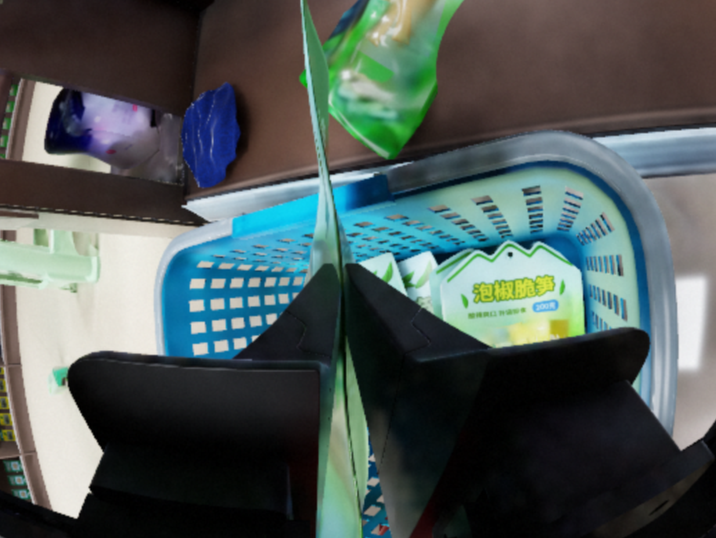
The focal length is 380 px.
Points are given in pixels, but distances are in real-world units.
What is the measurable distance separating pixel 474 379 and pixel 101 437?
0.045 m

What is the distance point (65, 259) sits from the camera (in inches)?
34.87

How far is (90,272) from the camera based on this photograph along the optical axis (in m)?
0.950

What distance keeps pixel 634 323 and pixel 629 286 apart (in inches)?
0.69

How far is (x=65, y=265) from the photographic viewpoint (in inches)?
34.88

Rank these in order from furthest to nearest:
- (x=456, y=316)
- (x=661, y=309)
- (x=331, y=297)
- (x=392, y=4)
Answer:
(x=456, y=316)
(x=392, y=4)
(x=661, y=309)
(x=331, y=297)

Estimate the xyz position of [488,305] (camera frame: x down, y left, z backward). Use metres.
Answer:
(0.034, -0.116, -0.323)

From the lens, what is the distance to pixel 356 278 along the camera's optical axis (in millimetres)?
94

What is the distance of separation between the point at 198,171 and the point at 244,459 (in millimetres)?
386

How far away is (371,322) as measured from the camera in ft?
0.252

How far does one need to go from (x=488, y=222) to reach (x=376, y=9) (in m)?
0.185

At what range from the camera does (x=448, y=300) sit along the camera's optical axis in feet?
1.087

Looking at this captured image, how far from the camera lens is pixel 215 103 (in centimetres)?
35.1

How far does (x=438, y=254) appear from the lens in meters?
0.395

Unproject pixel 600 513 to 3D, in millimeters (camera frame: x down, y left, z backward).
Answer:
(22, -23, -25)

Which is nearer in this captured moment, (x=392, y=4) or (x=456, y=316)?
(x=392, y=4)

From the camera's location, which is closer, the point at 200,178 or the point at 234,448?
the point at 234,448
